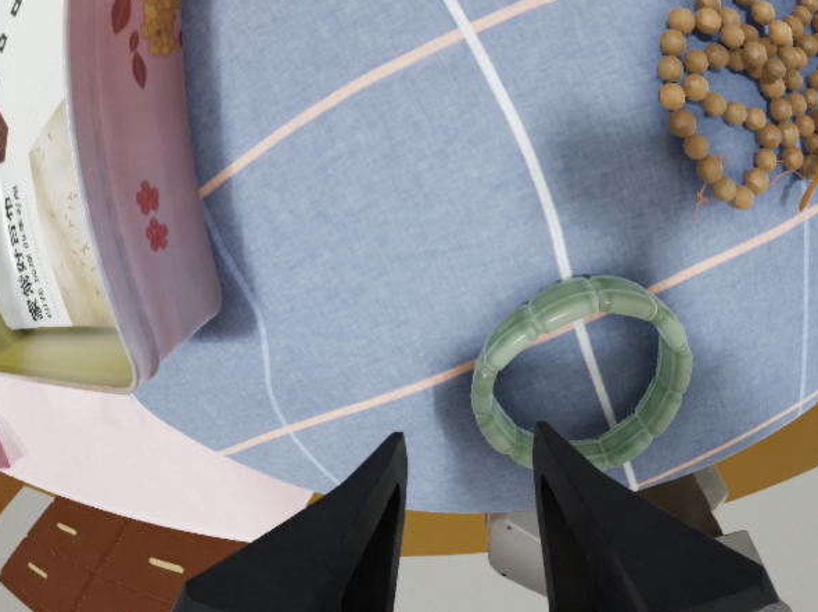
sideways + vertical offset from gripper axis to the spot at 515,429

right 1.6 cm / down 1.1 cm

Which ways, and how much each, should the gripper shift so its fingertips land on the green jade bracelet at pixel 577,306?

right 2.7 cm / up 4.0 cm / forward 0.8 cm

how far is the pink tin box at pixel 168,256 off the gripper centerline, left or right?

left 8.7 cm

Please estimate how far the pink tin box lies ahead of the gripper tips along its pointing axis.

0.7 cm

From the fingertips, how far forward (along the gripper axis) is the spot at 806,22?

1.9 cm

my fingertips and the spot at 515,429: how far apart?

2.7 cm

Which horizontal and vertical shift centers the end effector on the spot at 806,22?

right 10.5 cm / up 13.3 cm

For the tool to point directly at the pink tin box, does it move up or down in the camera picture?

up

